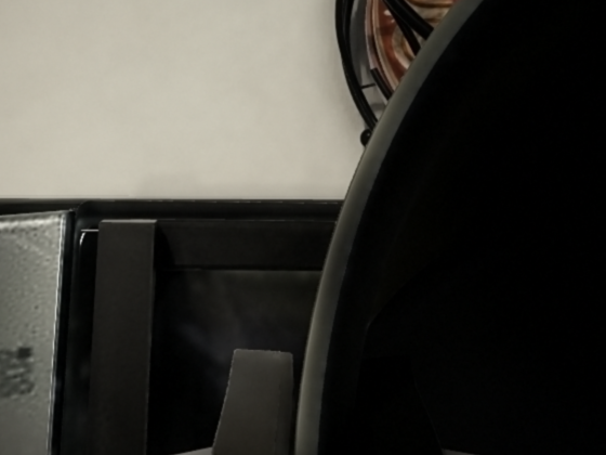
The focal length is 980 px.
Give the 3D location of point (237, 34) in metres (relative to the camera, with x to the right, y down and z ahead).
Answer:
(-0.020, -0.060, 0.304)

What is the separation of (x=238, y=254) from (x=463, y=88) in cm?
16.4

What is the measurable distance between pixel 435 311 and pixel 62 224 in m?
0.116

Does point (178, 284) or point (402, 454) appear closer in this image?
point (402, 454)

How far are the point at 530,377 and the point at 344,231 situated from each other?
4.81 inches

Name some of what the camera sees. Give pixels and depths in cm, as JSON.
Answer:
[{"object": "black wire basket", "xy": [407, 14], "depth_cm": 21.7}, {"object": "black stove grate", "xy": [116, 324], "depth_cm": 24.6}]

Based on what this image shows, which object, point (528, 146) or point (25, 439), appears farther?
point (25, 439)

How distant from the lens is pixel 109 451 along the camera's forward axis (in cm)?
23.6

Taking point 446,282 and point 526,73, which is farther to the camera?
point 446,282

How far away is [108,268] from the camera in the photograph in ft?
0.822

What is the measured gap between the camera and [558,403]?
20.1 cm

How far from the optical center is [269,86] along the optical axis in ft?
0.982

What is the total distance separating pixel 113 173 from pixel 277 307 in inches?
2.44

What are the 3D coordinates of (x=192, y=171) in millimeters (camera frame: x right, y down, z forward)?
(-33, -16, 289)

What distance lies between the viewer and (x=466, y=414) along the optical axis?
19.8 centimetres

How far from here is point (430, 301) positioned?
0.671 ft

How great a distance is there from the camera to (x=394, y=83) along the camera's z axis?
271 mm

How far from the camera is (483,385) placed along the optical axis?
0.656ft
